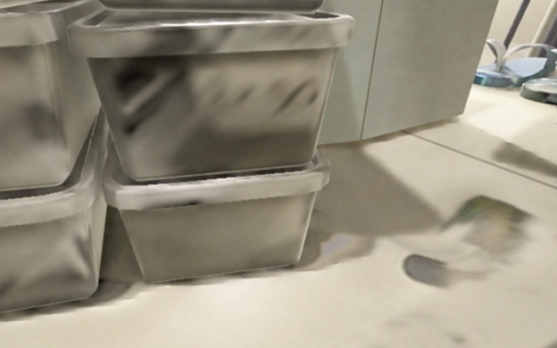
### Distance from the slipper at x=537, y=88 to the spot at x=327, y=179 in inches?
20.8 in

### Distance from the spot at x=553, y=254 to the spot at x=263, y=281 in inches?
7.4 in

### Distance from the spot at x=31, y=329 to the spot at x=70, y=340 in inches?
0.9 in

### Distance from the spot at x=162, y=197 to the spot at x=112, y=188 in inches?
0.9 in

### Now determine: the spot at x=112, y=188 or the slipper at x=537, y=88, which is farther from the camera?
the slipper at x=537, y=88

### Camera-to-spot at x=327, y=179 range in inches?
8.1 in

